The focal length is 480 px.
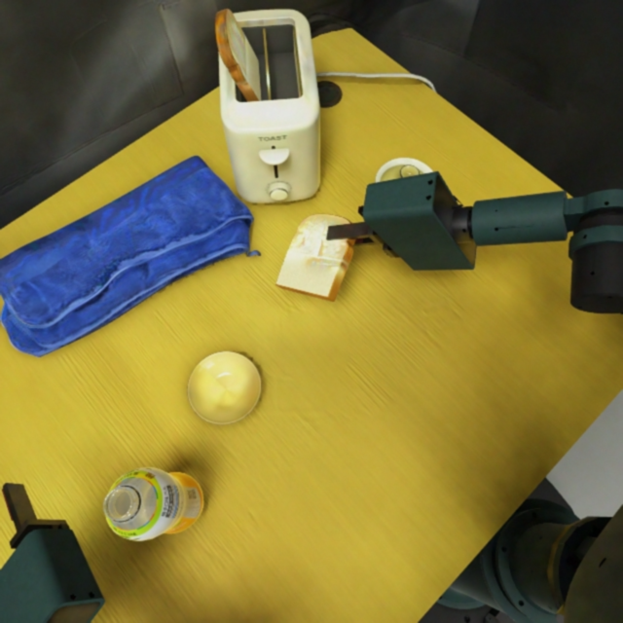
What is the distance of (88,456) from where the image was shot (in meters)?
0.614

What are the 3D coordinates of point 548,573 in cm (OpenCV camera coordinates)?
(24.2, 26.7, 49.1)

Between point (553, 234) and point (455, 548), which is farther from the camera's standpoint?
point (455, 548)

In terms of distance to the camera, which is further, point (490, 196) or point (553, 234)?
point (490, 196)

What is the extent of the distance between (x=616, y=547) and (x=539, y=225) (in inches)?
10.65

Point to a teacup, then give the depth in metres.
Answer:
(413,161), 0.708 metres

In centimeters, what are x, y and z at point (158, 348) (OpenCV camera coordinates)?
(-21.2, 5.1, 66.6)

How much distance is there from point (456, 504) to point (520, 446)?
0.114 metres

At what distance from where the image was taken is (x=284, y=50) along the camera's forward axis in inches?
28.03

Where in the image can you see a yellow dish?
(222,385)

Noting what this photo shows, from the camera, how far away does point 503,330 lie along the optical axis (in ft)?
2.215

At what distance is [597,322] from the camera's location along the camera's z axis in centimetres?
67.9

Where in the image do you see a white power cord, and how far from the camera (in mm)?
(375,75), 811 mm

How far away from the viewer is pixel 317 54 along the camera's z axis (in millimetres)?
865

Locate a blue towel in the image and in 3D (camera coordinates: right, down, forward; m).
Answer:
(186, 222), at (-0.183, -0.130, 0.703)

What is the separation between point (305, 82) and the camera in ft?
2.055

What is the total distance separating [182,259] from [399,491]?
1.390ft

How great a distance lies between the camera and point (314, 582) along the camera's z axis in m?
0.562

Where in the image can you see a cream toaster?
(265, 132)

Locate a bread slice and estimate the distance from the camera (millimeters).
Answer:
(314, 259), 588 millimeters

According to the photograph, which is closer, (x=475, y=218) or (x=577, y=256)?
(x=577, y=256)

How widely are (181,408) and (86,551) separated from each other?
7.71 inches

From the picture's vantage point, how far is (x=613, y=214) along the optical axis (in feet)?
1.350
